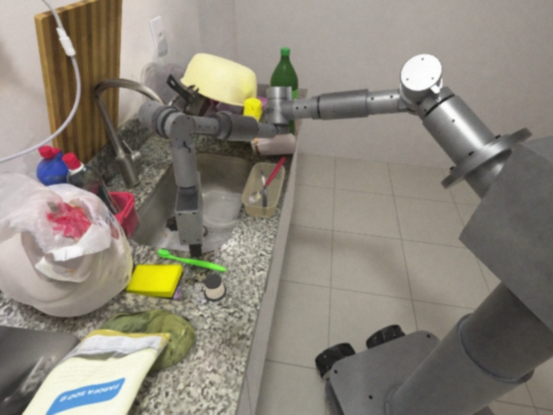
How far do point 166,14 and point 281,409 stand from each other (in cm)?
169.6

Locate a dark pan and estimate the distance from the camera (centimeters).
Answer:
(200, 109), 112.5 centimeters

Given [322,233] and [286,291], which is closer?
[286,291]

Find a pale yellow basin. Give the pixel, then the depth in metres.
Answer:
[210, 82], 1.098 metres

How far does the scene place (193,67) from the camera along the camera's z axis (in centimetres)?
111.9

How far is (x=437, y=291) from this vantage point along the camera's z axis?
5.759ft

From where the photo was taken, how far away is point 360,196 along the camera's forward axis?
7.709ft

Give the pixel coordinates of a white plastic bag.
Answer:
(34, 258)

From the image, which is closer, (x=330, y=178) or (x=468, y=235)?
(x=468, y=235)

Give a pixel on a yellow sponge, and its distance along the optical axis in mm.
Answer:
[168, 281], 684 mm

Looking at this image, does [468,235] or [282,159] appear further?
[282,159]

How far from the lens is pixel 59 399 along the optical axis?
1.475 ft

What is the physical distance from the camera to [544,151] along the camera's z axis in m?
0.441

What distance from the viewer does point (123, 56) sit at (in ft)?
3.315

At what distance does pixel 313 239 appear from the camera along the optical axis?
2.027 m

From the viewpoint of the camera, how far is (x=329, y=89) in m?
2.350

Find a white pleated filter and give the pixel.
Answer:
(217,289)

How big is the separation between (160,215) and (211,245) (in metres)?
0.193

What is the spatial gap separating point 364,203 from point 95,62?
75.58 inches

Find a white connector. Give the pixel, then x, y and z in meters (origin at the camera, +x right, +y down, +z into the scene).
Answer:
(71, 54), at (-0.394, -0.295, 0.595)

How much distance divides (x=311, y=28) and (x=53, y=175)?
6.422ft

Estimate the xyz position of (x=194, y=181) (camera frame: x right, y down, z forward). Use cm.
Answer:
(-16.1, -5.0, 61.0)

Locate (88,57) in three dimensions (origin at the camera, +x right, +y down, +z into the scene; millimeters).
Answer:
(-428, -342, 706)
